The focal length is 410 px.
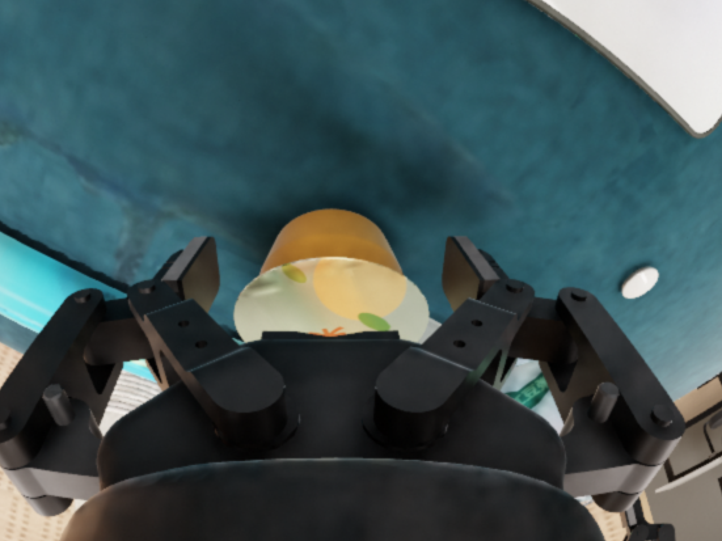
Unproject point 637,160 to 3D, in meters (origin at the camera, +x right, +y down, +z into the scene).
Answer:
(0.141, -0.053, 0.172)

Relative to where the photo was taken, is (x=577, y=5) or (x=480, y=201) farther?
(x=480, y=201)

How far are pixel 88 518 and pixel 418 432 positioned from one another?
47mm

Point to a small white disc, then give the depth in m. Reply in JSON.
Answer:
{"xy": [647, 273], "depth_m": 0.227}

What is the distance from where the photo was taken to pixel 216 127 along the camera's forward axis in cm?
15.2

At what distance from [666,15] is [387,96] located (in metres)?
0.125

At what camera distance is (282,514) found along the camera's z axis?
25 mm

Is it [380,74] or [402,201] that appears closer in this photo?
[380,74]

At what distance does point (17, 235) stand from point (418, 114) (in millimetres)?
231

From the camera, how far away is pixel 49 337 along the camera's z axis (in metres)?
0.078

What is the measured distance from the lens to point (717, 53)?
4.72 inches

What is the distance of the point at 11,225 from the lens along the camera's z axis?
0.178 metres

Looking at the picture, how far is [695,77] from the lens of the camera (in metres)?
0.131

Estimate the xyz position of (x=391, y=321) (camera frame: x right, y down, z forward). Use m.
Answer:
(0.013, 0.021, 0.171)

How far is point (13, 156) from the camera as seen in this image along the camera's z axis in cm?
14.7

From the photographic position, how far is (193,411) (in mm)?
66

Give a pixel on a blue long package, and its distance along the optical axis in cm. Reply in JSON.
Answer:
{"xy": [12, 279], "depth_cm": 16.4}

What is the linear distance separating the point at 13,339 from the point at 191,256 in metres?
0.294

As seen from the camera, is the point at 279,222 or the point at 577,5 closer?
the point at 577,5
